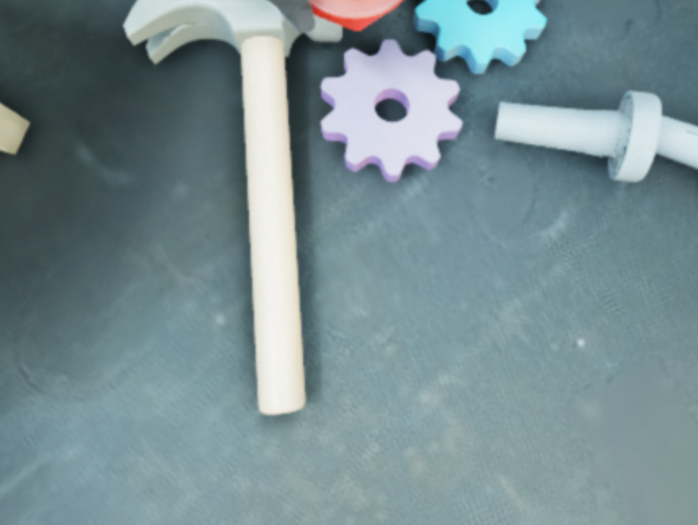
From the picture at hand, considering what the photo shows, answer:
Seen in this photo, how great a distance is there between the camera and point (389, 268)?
7.84 inches

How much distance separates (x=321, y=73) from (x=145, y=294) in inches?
4.09

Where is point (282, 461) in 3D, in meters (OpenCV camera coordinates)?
(-0.021, 0.066, 0.191)

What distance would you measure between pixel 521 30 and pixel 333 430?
16.5 centimetres

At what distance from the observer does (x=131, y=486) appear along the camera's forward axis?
19.1cm

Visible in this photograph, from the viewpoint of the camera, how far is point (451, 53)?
204 mm

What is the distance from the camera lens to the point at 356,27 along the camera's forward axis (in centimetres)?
14.9

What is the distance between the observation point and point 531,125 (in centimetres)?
18.9

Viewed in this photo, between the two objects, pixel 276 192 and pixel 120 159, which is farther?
pixel 120 159

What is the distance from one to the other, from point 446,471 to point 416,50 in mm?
159

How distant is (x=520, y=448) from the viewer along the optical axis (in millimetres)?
190

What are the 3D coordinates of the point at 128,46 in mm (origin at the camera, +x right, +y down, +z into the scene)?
(-82, -82, 211)

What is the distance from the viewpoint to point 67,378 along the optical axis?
0.642 ft

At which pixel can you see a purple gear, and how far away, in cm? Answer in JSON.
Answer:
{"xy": [416, 143], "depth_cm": 19.5}

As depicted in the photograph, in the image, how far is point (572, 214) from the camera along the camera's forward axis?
7.91 inches

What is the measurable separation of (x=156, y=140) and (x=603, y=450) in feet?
0.649

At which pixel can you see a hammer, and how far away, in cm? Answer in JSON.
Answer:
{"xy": [171, 5], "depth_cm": 18.5}
